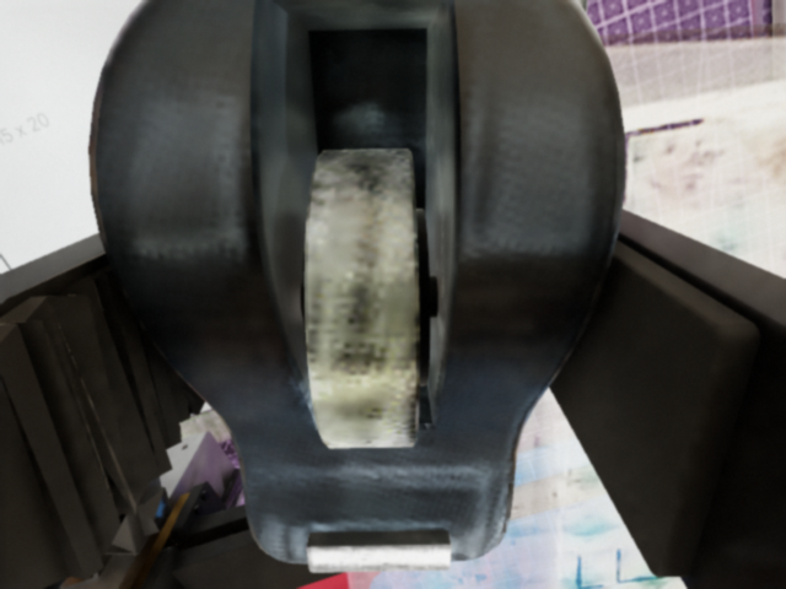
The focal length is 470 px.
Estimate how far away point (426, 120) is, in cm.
7.9
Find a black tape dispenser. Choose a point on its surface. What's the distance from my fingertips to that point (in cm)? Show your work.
Where the fingertips would meet: pixel (375, 286), depth ≈ 8.2 cm
Black tape dispenser: pixel (302, 188), depth ≈ 6.7 cm
Forward = object depth - fingertip depth = 6.7 - 8.2 = -1.5 cm
Right of the fingertips ≈ -1.0 cm
Down from the fingertips ≈ -1.4 cm
Distance = √(forward² + right² + down²) = √((-1.5)² + (-1.0)² + (-1.4)²) = 2.3 cm
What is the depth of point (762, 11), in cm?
20.1
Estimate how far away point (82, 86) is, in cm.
21.0
